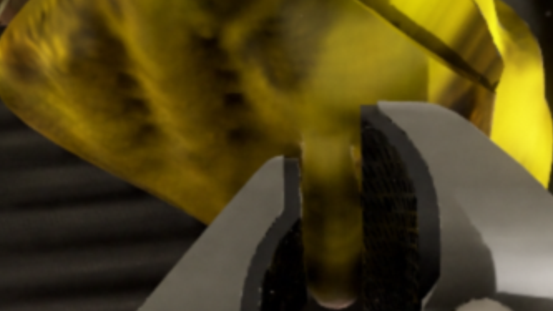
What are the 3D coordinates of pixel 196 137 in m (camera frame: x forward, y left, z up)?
(0.139, 0.014, 0.003)

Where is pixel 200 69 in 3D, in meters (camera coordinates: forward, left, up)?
(0.133, 0.013, 0.015)

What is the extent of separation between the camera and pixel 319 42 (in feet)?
0.406

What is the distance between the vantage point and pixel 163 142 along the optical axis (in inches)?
5.73

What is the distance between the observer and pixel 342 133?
0.123 metres

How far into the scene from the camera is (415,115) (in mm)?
96

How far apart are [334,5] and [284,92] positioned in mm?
17

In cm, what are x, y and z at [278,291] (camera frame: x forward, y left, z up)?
(11.1, 0.0, -2.0)

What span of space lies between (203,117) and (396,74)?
0.120 feet

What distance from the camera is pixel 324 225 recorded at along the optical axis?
0.123 meters

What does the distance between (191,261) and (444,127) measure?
0.129 feet

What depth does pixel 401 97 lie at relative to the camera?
122mm

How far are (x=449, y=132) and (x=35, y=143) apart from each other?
28.1 centimetres

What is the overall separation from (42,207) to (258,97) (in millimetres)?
232

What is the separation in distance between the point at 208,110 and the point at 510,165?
0.064m

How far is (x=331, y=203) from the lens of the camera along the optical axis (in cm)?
12.2

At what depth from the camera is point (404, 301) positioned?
0.343 ft

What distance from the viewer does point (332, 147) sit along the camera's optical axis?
0.400 feet
